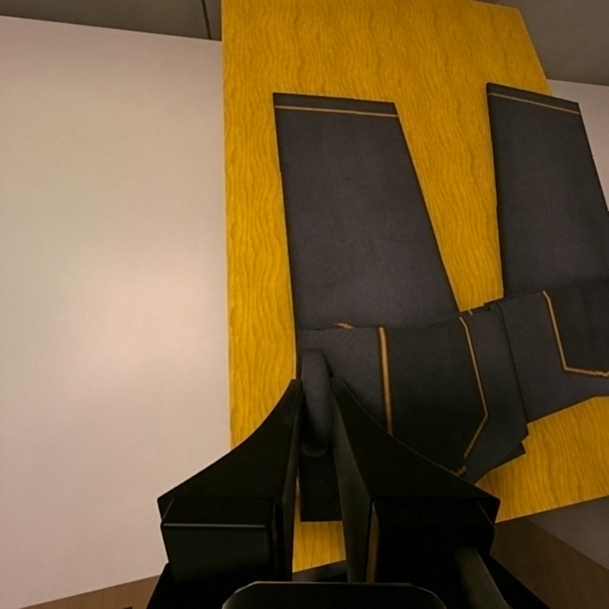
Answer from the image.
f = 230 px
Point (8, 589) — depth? 6.9 inches.
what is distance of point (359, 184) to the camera 7.6 inches.
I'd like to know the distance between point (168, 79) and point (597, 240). 19.8 inches.
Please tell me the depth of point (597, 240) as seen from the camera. 8.4 inches.
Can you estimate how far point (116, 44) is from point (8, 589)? 21.9 inches.
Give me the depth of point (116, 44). 11.7 inches.
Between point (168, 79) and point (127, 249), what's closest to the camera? Point (127, 249).
